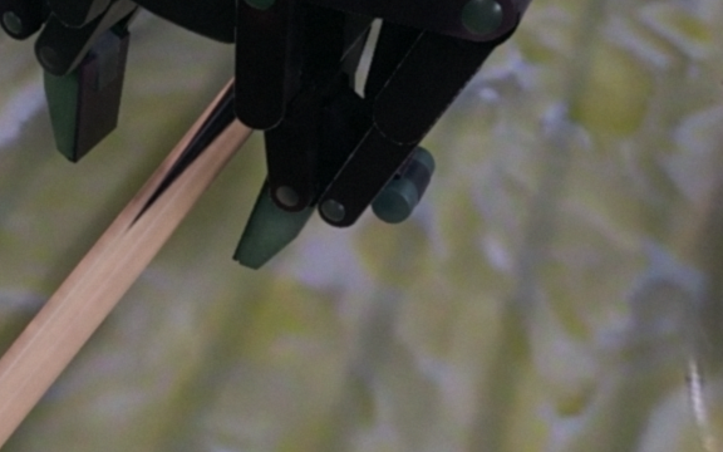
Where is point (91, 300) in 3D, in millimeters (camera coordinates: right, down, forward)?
(-73, 20, 198)

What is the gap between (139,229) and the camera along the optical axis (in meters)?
0.211

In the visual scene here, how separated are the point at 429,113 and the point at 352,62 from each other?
0.038 metres

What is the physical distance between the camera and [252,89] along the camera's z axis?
143 mm

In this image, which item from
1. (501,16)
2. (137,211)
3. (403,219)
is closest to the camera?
(501,16)

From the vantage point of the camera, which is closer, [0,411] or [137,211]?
[0,411]

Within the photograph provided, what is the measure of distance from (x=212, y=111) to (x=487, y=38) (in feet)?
0.425

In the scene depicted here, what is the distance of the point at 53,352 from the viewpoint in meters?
0.190

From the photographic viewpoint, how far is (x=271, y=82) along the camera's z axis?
14.0 cm

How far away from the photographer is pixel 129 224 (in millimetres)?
211

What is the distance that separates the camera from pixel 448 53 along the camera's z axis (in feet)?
0.444

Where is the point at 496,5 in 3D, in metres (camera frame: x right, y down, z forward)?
(0.021, -0.034, 0.122)

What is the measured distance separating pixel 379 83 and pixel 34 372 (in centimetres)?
11.3

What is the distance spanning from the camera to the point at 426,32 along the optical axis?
0.134m

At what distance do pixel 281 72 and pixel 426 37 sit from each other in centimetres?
2.6

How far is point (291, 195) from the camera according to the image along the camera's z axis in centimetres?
17.1

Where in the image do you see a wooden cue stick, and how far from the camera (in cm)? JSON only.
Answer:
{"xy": [97, 286], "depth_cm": 20.0}

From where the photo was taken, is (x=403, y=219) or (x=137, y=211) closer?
(x=403, y=219)
